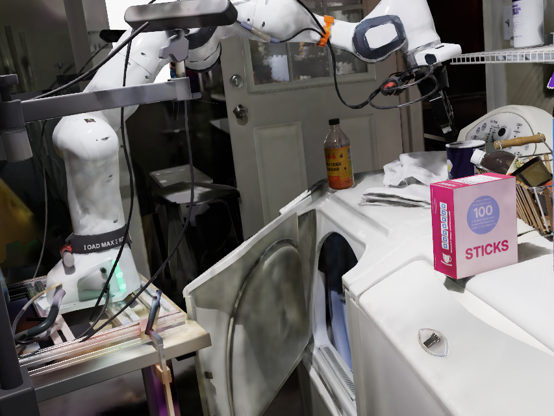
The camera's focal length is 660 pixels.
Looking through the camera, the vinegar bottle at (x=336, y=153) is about 5.7 ft away.
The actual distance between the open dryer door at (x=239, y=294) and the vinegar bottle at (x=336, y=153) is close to 1.6 ft.
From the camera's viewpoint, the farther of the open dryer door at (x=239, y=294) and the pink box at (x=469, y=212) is the open dryer door.
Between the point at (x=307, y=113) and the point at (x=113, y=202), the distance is 5.8 ft.
